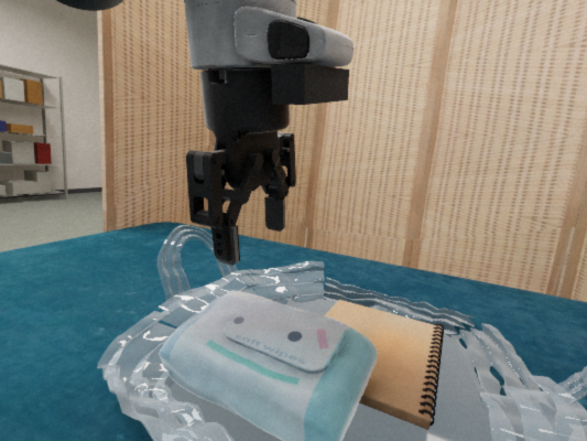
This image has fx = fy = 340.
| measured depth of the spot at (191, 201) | 11 inches. |
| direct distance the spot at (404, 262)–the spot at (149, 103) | 42 inches. |
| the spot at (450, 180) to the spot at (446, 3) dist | 24 inches. |
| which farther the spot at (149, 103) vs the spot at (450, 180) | The spot at (450, 180). |
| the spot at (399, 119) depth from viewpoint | 52 inches. |
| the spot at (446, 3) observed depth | 46 inches. |
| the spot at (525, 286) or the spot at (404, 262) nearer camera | The spot at (525, 286). |
